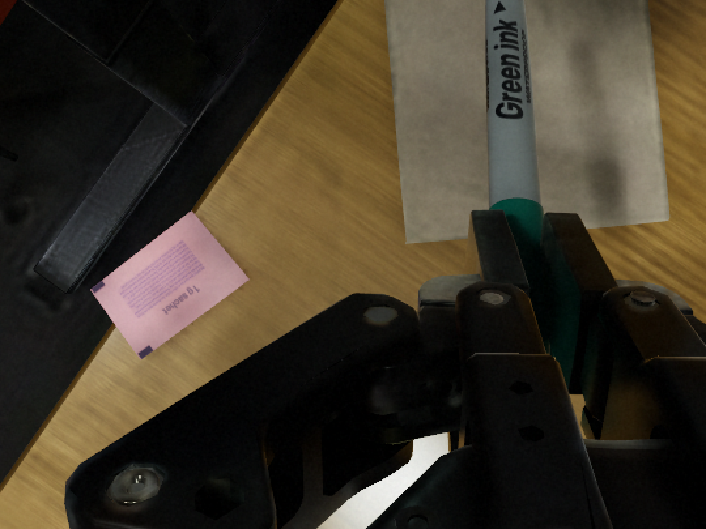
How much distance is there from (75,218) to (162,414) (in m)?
0.988

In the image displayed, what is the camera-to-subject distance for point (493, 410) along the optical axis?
0.092 meters

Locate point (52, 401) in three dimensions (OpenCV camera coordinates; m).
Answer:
(-0.423, 0.193, 1.101)

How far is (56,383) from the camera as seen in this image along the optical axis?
110.1 centimetres

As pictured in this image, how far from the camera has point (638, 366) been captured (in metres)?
0.108

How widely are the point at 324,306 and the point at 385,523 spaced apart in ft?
0.742

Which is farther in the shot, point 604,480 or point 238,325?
point 238,325

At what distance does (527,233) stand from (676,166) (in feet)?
0.555

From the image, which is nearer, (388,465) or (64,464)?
(388,465)

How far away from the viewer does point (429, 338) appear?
4.83 inches

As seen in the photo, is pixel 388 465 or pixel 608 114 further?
pixel 608 114

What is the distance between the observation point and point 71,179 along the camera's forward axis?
1101 millimetres

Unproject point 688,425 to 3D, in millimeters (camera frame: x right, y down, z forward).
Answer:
(39, 19, 91)

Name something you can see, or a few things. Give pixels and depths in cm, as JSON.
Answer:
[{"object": "marker", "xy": [521, 154], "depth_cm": 17.7}, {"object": "pink packet", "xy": [173, 263], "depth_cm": 31.0}]

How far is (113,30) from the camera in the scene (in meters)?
0.688

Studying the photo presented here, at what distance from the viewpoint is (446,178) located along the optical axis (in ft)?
1.012

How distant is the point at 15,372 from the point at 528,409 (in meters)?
1.136

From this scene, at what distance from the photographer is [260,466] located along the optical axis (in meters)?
0.089
